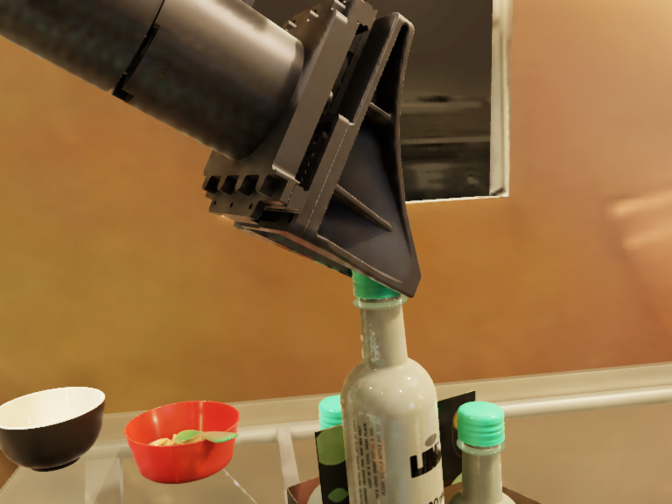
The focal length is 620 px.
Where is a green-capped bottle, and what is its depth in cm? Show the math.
Location: (379, 397)
Edge pixels: (340, 405), (436, 397)
Span in pixels = sqrt((436 - 340)^2 + (405 - 397)^2) = 96 px
Real span ≈ 4.7 cm
Depth = focal length * real span / span in pixels = 620 * 4.7 / 96 = 30.4 cm
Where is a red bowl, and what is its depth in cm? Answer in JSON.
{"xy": [185, 467], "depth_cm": 60.8}
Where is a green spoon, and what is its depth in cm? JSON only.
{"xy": [224, 437], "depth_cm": 57.6}
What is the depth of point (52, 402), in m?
0.724
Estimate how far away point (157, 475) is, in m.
0.612
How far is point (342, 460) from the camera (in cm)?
33.5
